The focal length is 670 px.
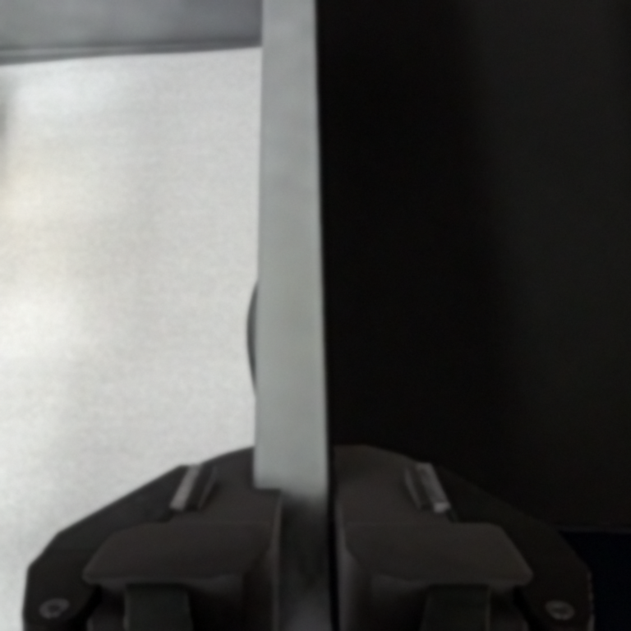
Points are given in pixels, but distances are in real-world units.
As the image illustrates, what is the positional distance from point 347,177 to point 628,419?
159 mm

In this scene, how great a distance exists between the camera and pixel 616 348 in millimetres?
276

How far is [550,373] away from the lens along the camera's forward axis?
0.272 meters

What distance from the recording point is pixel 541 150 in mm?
320

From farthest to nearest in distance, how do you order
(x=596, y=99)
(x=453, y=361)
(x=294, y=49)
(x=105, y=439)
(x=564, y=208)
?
(x=596, y=99) → (x=564, y=208) → (x=453, y=361) → (x=105, y=439) → (x=294, y=49)

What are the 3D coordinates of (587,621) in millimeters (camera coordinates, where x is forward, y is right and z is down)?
(86, 35, 39)

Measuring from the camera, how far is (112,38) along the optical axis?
334 millimetres

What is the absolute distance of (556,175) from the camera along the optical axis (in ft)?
1.029

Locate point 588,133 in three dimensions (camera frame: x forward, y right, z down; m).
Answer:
(0.324, 0.133, -0.088)

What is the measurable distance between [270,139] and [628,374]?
0.183 metres

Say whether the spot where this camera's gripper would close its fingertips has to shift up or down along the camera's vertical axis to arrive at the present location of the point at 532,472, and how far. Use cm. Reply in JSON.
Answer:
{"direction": "down", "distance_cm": 2.1}

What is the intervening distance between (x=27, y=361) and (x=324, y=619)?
0.186 m

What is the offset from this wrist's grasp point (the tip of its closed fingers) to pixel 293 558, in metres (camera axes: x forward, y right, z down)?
(-0.049, -0.003, 0.008)

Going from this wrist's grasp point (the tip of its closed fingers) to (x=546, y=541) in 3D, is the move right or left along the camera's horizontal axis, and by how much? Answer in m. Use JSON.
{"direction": "right", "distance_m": 0.038}

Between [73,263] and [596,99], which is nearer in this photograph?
[73,263]

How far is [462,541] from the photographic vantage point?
106mm

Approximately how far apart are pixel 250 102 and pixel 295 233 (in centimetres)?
18.3

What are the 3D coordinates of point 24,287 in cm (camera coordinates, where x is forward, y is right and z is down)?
(28.1, -12.2, -1.2)

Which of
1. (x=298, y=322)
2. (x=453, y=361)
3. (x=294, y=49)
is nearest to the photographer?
(x=298, y=322)

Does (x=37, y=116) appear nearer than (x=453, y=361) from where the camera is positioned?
No

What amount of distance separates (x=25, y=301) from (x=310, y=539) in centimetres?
19.6

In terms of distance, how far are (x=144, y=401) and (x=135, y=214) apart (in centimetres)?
8.7

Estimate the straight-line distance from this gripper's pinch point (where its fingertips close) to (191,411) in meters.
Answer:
0.091

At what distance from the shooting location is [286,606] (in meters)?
0.126

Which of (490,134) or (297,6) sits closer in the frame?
(297,6)

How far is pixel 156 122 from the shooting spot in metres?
0.317

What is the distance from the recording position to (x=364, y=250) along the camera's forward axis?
0.974ft
